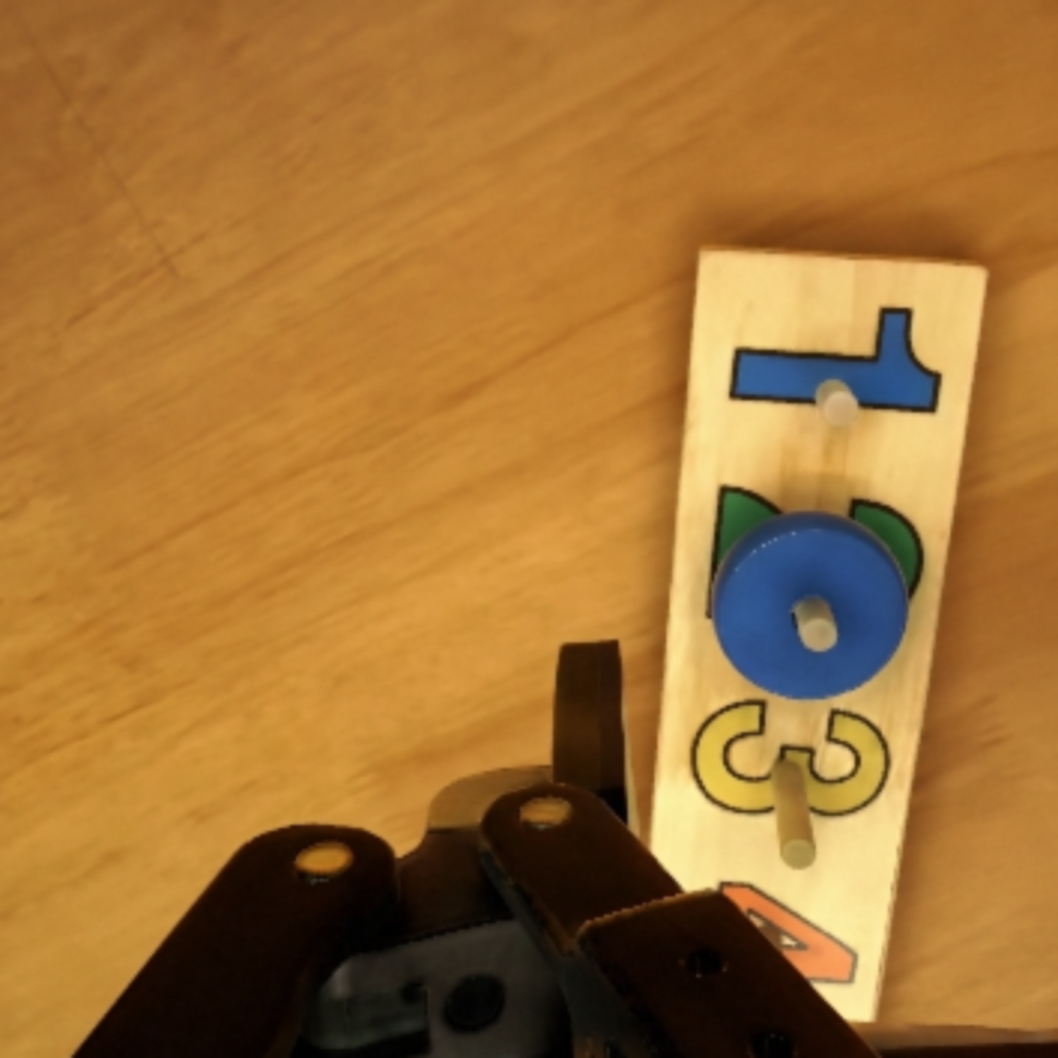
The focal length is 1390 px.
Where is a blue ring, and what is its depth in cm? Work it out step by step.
Location: (778, 587)
Opposite edges: (712, 605), (908, 605)
Size in pixels = 908 − 712 = 196 px
Physical size ≈ 3.8 cm
Distance from the camera = focal length × physical size ÷ size in pixels = 1390 × 3.8 ÷ 196 = 26.9 cm
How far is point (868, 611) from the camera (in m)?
0.269
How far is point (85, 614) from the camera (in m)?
0.302
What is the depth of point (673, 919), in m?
0.096
